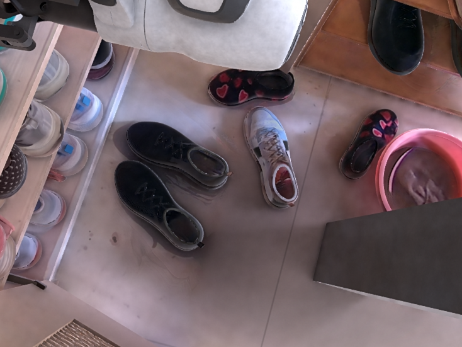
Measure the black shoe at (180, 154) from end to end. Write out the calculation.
Real size ≈ 25.4 cm
Edges: (127, 128), (227, 178)
Size in the image = √((227 − 127)² + (178 − 128)²) = 112 px
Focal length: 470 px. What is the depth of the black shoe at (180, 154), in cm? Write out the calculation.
Depth = focal length × real size / size in the image = 470 × 25.4 / 112 = 106.6 cm
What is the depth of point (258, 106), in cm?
114.4
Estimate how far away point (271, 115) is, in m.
1.136
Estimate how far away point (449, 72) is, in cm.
103.6
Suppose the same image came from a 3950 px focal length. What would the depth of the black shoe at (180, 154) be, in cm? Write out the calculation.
Depth = focal length × real size / size in the image = 3950 × 25.4 / 112 = 895.8 cm
